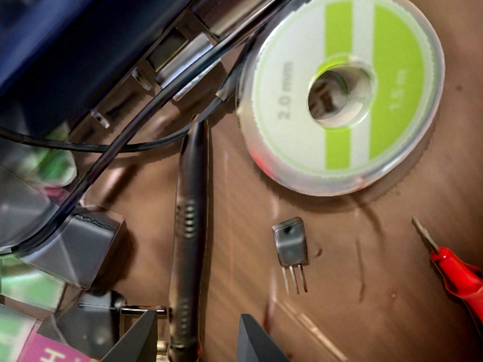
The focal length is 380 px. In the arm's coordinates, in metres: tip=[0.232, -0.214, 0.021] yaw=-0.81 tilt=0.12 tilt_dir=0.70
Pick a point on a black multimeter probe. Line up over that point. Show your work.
Black multimeter probe: pixel (190, 256)
Spot straight below the gripper: (198, 281)
Offset right in the image ≈ -0.003 m
Offset up in the image ≈ 0.010 m
Image right, in the arm's axes = (cos(yaw), sin(yaw)) = (cos(-0.81), sin(-0.81)) = (0.689, -0.724)
Image up, in the arm's axes = (-sin(yaw), cos(yaw)) = (0.724, 0.689)
Move = offset right × image right + offset up × image up = -0.003 × (0.689, -0.724) + 0.010 × (0.724, 0.689) = (0.005, 0.009) m
New position = tip + move = (0.232, -0.214) + (0.005, 0.009) = (0.237, -0.205) m
Distance to move = √(0.005² + 0.009²) = 0.010 m
Lined up before moving (within 0.02 m)? 0.010 < 0.02, so yes
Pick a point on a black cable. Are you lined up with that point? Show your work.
Black cable: pixel (94, 172)
Spot straight below the gripper: (198, 281)
Offset right in the image ≈ -0.034 m
Offset up in the image ≈ 0.041 m
Image right, in the arm's axes = (cos(yaw), sin(yaw)) = (cos(-0.81), sin(-0.81)) = (0.689, -0.724)
Image up, in the arm's axes = (-sin(yaw), cos(yaw)) = (0.724, 0.689)
Move = offset right × image right + offset up × image up = -0.034 × (0.689, -0.724) + 0.041 × (0.724, 0.689) = (0.006, 0.053) m
New position = tip + move = (0.232, -0.214) + (0.006, 0.053) = (0.238, -0.161) m
Distance to move = √(0.006² + 0.053²) = 0.053 m
Lined up (within 0.02 m)? 0.053 ≥ 0.02, so no
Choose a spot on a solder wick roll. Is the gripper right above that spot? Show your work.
Solder wick roll: pixel (375, 80)
Spot straight below the gripper: (198, 281)
Offset right in the image ≈ 0.049 m
Offset up in the image ≈ 0.071 m
Image right, in the arm's axes = (cos(yaw), sin(yaw)) = (cos(-0.81), sin(-0.81)) = (0.689, -0.724)
Image up, in the arm's axes = (-sin(yaw), cos(yaw)) = (0.724, 0.689)
Move = offset right × image right + offset up × image up = 0.049 × (0.689, -0.724) + 0.071 × (0.724, 0.689) = (0.085, 0.013) m
New position = tip + move = (0.232, -0.214) + (0.085, 0.013) = (0.317, -0.201) m
Distance to move = √(0.085² + 0.013²) = 0.086 m
Lined up (within 0.02 m)? 0.086 ≥ 0.02, so no
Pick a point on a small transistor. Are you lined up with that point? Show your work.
Small transistor: pixel (296, 250)
Spot straight below the gripper: (198, 281)
Offset right in the image ≈ 0.037 m
Offset up in the image ≈ 0.011 m
Image right, in the arm's axes = (cos(yaw), sin(yaw)) = (cos(-0.81), sin(-0.81)) = (0.689, -0.724)
Image up, in the arm's axes = (-sin(yaw), cos(yaw)) = (0.724, 0.689)
Move = offset right × image right + offset up × image up = 0.037 × (0.689, -0.724) + 0.011 × (0.724, 0.689) = (0.033, -0.019) m
New position = tip + move = (0.232, -0.214) + (0.033, -0.019) = (0.265, -0.233) m
Distance to move = √(0.033² + (-0.019)²) = 0.038 m
Lined up (within 0.02 m)? 0.038 ≥ 0.02, so no
